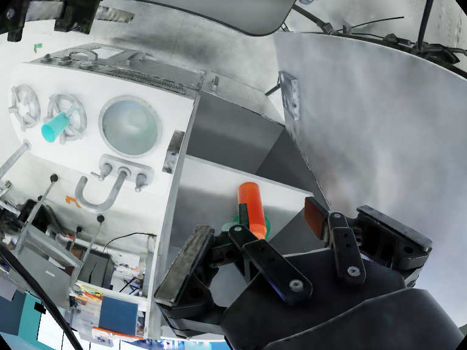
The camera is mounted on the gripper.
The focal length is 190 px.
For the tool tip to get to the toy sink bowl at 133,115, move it twenty-nine centimetres left, ten centimetres up and thirty-one centimetres forward.
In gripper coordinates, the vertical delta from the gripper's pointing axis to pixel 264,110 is eleven centimetres up.
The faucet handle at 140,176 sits thirty-nine centimetres from the gripper's fingertips.
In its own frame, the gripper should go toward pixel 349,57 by seven centimetres right and fourteen centimetres up.
